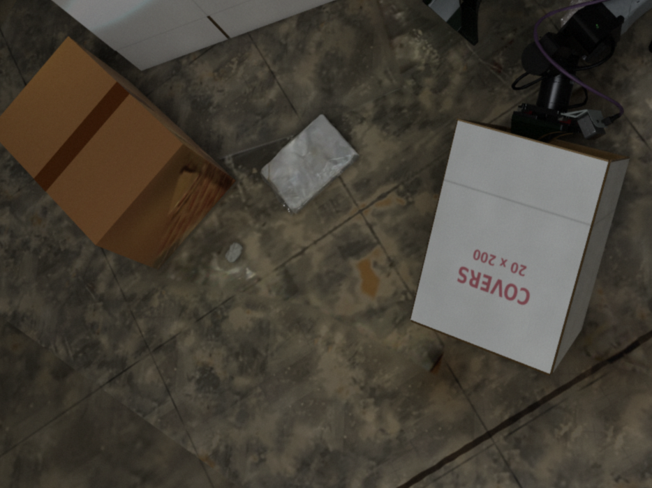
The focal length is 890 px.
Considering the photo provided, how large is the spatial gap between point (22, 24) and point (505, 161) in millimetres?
1668

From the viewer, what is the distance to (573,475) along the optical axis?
1.810 m

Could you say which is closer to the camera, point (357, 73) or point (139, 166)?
point (139, 166)

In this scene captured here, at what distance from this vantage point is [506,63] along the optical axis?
6.759 ft

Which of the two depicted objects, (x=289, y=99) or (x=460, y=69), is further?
(x=289, y=99)

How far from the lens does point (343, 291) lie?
81.32 inches

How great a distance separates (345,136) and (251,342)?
0.547 meters

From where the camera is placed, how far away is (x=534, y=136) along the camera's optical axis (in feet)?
5.159

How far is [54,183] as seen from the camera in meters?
2.060

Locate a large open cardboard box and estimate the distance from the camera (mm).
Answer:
[491,249], 1537 mm

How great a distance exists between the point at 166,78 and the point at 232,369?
0.808m

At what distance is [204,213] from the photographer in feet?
7.289

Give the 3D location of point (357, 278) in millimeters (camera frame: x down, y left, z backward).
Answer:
(81, -74, -2061)

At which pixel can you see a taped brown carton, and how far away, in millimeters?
(90, 134), 2058 millimeters

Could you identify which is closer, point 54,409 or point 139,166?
point 139,166

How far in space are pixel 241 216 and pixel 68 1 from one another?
64.2 centimetres

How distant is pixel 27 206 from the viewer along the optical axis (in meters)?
2.422

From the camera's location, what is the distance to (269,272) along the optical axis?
7.018 feet

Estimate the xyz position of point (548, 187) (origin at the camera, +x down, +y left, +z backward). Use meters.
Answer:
(-0.095, -0.373, -1.480)
